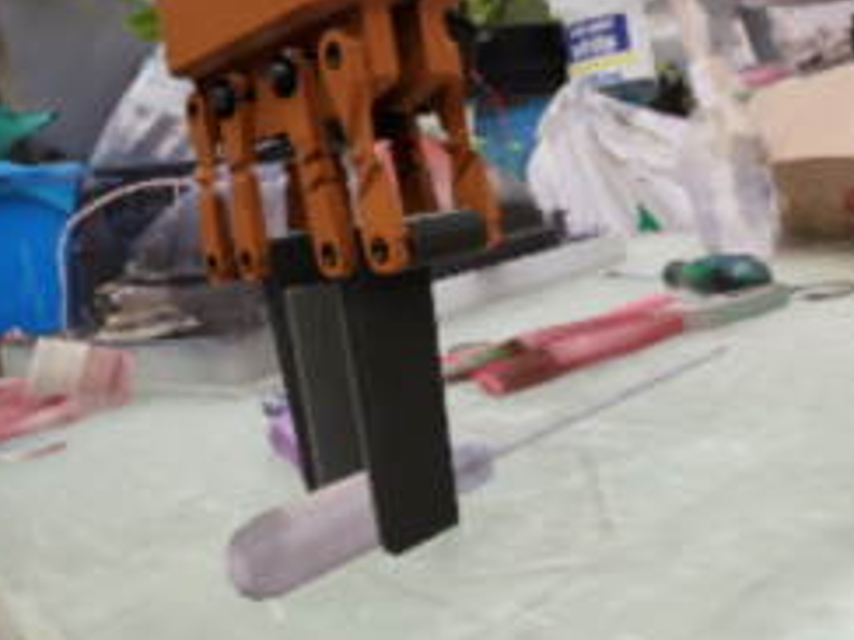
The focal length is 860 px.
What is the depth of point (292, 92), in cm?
19.1
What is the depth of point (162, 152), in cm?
102.9
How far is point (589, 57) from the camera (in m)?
1.533
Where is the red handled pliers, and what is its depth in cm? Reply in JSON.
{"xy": [582, 340], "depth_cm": 41.0}
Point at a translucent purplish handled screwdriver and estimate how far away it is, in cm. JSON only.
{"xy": [285, 536], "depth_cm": 19.3}
